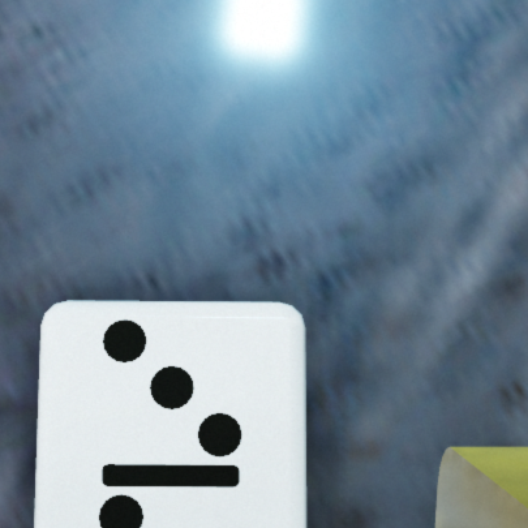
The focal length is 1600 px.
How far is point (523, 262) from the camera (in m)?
0.146
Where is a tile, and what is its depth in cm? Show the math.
Pixel: (134, 483)
Opposite edges: (35, 481), (306, 483)
Size in the image = sqrt((306 - 35)^2 + (483 - 481)^2) = 271 px
Real size ≈ 2.2 cm
Depth = focal length * real size / size in the image = 1600 * 2.2 / 271 = 13.0 cm
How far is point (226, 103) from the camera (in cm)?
15.0
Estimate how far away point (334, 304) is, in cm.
14.5
